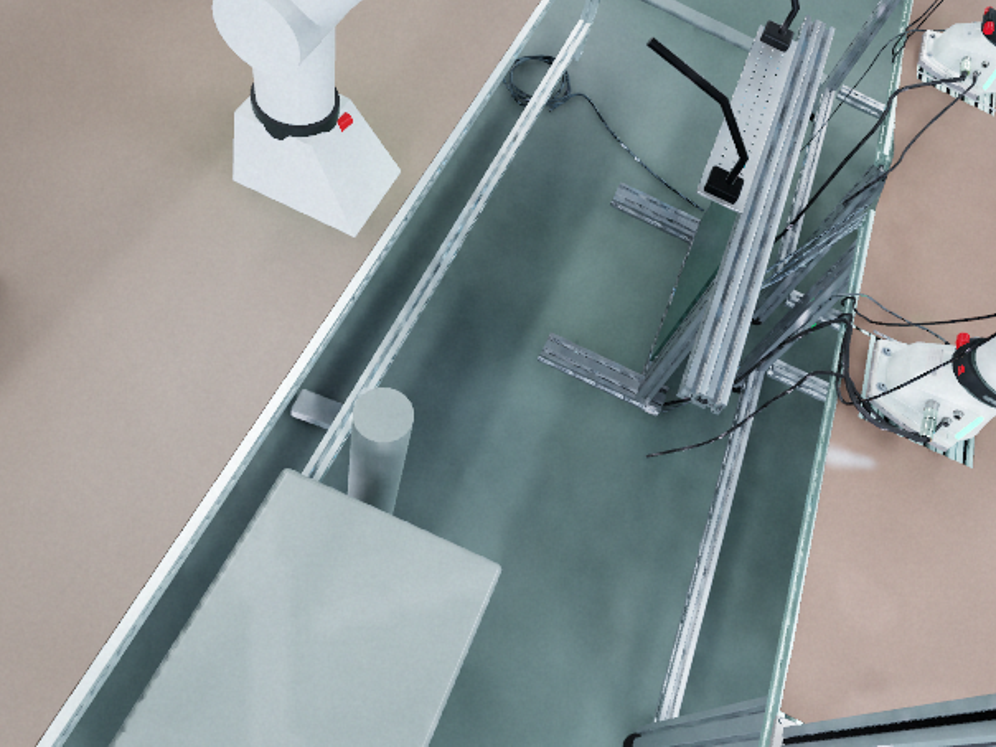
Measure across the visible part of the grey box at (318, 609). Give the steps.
True size: about 36.8 cm
Opposite edges: (230, 554), (450, 692)
Size in pixels = sqrt((450 - 230)^2 + (692 - 554)^2) = 260 px
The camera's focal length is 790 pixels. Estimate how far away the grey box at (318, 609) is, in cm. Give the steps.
Distance = focal length * true size / size in pixels = 790 * 36.8 / 260 = 111.8 cm
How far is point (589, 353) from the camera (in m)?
2.163
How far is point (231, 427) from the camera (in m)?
1.111
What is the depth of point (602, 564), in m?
1.927
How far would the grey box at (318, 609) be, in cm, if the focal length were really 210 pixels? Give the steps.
Distance = focal length * true size / size in pixels = 210 * 36.8 / 260 = 29.7 cm
